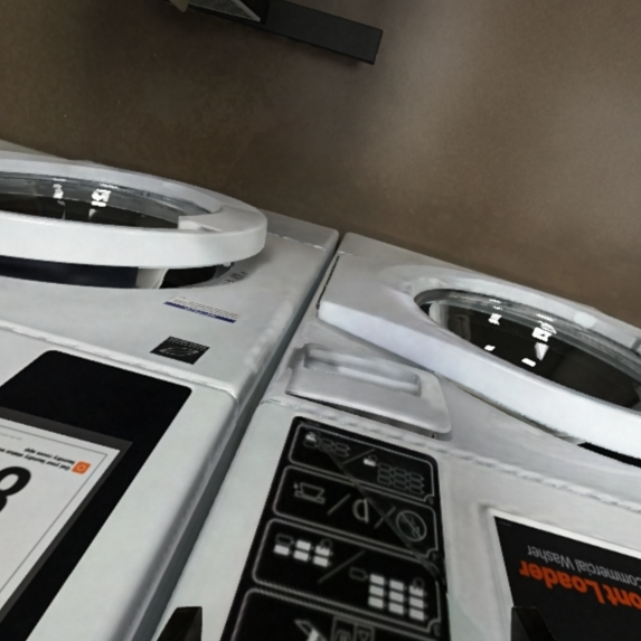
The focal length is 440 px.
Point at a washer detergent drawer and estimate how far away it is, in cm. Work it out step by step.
Pixel: (323, 366)
Edge pixels: (284, 360), (447, 410)
Size in the image = sqrt((447 - 284)^2 + (410 - 360)^2) = 170 px
True size: about 14.6 cm
Distance = focal length * true size / size in the image = 440 * 14.6 / 170 = 37.8 cm
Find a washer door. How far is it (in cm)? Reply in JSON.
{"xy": [635, 387], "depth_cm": 65.0}
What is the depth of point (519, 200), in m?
1.138
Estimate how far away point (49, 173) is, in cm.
75.0
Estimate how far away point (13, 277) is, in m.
0.413
